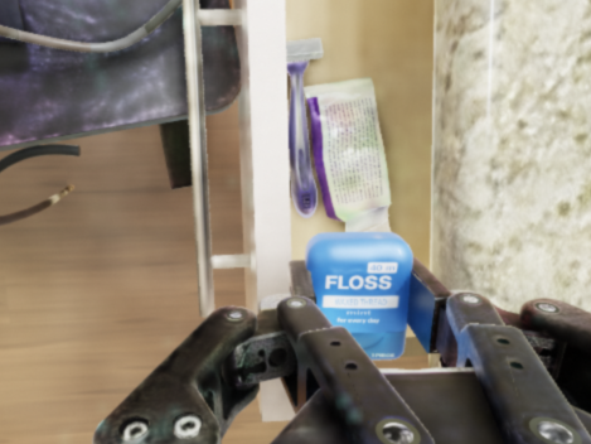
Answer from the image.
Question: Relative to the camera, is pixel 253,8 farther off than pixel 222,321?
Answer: Yes

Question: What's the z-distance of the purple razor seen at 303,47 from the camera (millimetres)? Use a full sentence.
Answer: The camera is separated from the purple razor seen at 303,47 by 311 mm.

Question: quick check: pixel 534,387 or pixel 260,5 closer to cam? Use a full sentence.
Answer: In the depth comparison of pixel 534,387 and pixel 260,5, the closer one is pixel 534,387.

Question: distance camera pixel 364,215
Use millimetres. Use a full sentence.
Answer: From the viewpoint of this photo, pixel 364,215 is 316 mm away.

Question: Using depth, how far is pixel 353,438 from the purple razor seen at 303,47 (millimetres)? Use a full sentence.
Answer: The direct distance between pixel 353,438 and the purple razor seen at 303,47 works out to 291 mm.

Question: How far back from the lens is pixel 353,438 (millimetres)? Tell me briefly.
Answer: Looking through the camera, pixel 353,438 is about 71 mm away.

